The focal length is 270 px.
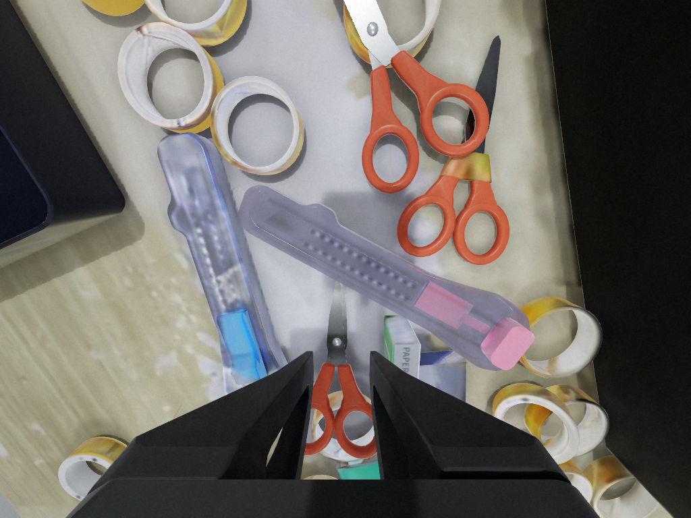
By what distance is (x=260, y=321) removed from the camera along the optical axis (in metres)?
0.129

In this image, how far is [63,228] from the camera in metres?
0.105

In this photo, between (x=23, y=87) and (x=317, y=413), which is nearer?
(x=23, y=87)

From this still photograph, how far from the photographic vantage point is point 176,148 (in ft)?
0.364

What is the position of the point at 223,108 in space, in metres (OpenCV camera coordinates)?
(-0.050, -0.062, 0.110)

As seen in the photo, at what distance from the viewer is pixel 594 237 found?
0.116 meters

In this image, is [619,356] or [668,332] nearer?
[668,332]

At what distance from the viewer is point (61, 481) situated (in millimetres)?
150

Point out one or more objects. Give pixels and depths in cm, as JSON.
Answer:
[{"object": "orange scissors", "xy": [337, 340], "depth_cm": 13.4}]

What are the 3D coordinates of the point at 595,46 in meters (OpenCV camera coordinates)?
(0.085, -0.073, 0.092)

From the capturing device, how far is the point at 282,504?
35 millimetres

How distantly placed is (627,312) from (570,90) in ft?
0.306

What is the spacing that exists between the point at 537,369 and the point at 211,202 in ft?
0.579

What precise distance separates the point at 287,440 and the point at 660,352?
0.143 metres

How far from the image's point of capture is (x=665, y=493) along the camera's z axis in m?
0.123

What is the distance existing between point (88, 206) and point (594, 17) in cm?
19.3

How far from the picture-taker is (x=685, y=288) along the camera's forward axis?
0.286 feet

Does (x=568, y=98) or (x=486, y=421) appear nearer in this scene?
(x=486, y=421)
